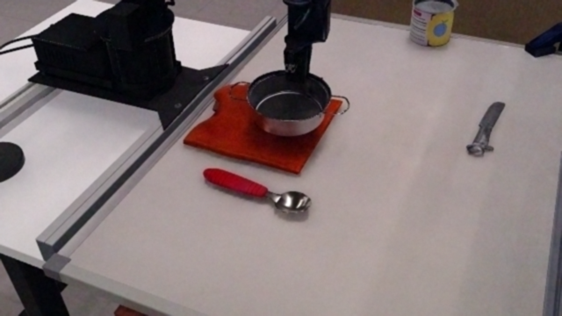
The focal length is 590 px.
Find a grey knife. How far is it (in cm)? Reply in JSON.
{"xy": [481, 138], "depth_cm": 71.6}
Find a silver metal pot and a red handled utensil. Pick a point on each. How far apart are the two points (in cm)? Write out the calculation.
Silver metal pot: at (293, 113), depth ≈ 71.8 cm
Red handled utensil: at (251, 188), depth ≈ 64.6 cm
Offset across the image ≈ 9.9 cm
Depth offset = 71.8 − 64.6 = 7.2 cm
Straight-line distance = √(offset across the image² + depth offset²) = √(9.9² + 7.2²) = 12.2 cm
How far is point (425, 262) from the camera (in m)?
0.574
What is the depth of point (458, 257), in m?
0.578
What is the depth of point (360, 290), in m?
0.550
